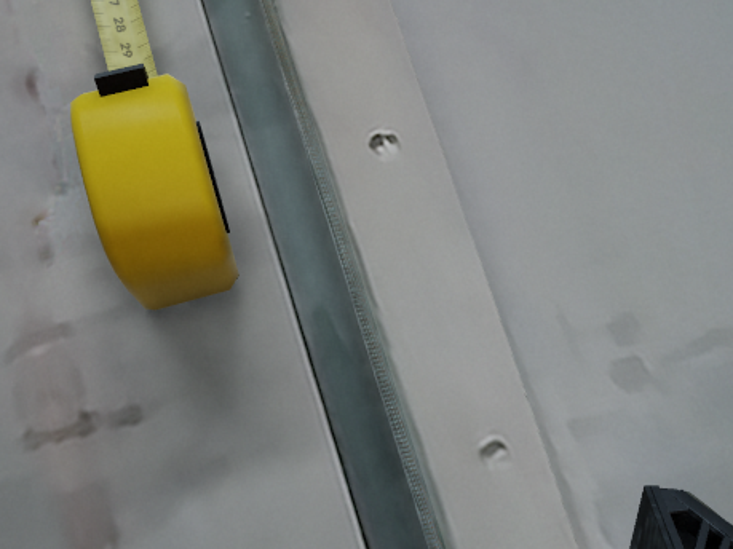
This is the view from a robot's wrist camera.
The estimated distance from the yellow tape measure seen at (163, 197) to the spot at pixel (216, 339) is 6.2 cm.
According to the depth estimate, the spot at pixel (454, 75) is 30.6 cm from the camera.
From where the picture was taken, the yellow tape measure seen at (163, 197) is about 21.2 cm away.
